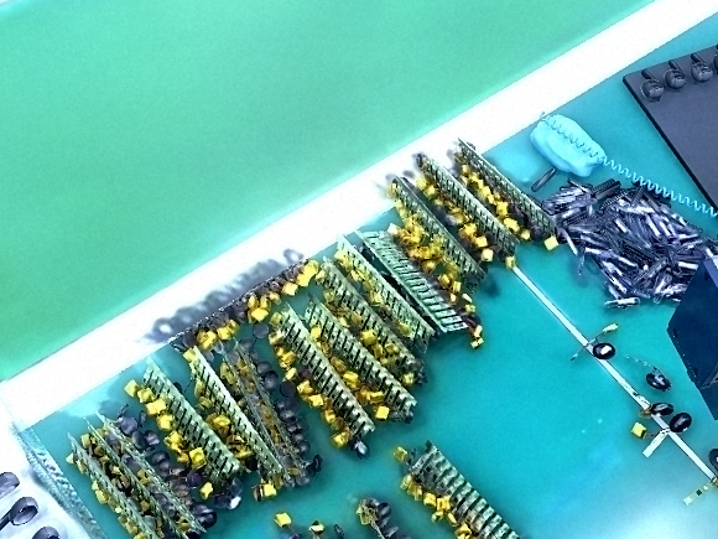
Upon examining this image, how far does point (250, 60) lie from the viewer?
97.4 centimetres

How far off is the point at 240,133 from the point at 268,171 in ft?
0.17

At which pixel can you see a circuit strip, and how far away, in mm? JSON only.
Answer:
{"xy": [237, 306], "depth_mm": 811}

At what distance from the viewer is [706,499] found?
0.73 m

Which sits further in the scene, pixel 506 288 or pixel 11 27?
pixel 11 27

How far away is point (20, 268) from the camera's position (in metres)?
0.86

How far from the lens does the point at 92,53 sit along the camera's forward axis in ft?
3.22

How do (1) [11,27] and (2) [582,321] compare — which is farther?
(1) [11,27]

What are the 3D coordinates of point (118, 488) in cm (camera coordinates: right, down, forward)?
(-17.0, 15.5, 73.9)

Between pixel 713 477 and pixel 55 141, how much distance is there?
620 mm

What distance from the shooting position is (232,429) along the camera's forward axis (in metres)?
0.76

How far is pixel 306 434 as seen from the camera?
30.27 inches

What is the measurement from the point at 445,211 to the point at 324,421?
0.696ft

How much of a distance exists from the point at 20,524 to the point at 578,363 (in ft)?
1.38

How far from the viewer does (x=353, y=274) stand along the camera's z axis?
2.717 ft

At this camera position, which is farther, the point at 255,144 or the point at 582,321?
the point at 255,144

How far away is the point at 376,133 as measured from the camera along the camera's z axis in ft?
3.03

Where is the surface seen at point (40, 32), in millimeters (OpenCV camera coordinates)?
(-307, -228, 998)
